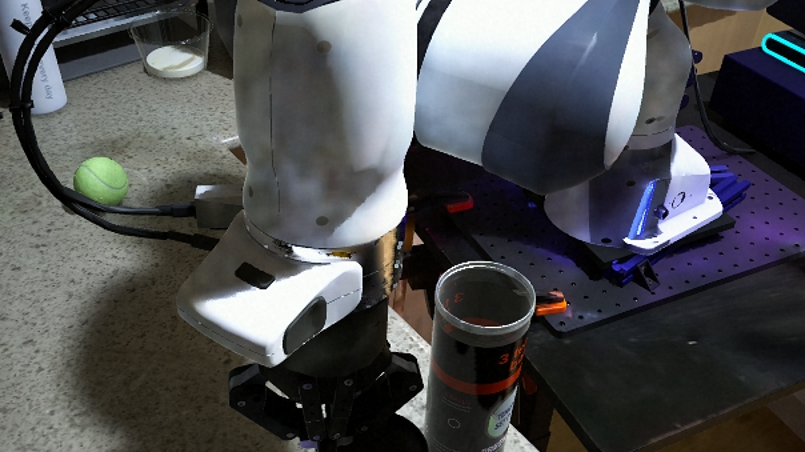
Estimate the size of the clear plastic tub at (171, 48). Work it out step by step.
Physical size: about 11.3 cm
Edges: (136, 44), (208, 44)
Size in the image = 208 - 136 = 72 px
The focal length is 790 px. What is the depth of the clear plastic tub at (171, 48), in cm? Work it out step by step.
Depth = focal length * physical size / size in the image = 790 * 11.3 / 72 = 124.0 cm
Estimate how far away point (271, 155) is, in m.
0.36
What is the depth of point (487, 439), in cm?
65.7
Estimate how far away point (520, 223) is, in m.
1.02
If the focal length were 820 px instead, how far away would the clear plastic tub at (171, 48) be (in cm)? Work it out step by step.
Depth = focal length * physical size / size in the image = 820 * 11.3 / 72 = 128.7 cm
